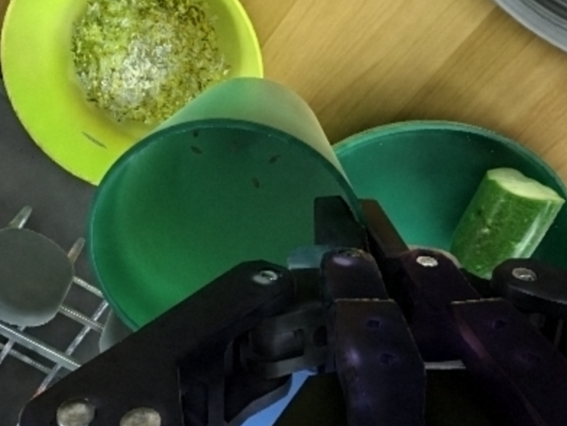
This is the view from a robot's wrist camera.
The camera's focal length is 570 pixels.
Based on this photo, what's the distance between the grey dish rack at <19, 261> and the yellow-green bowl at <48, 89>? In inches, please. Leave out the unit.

3.8

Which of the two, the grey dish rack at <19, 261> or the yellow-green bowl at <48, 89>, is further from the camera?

yellow-green bowl

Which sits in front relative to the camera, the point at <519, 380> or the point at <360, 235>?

point at <519, 380>

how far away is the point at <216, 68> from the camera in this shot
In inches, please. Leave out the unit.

11.7

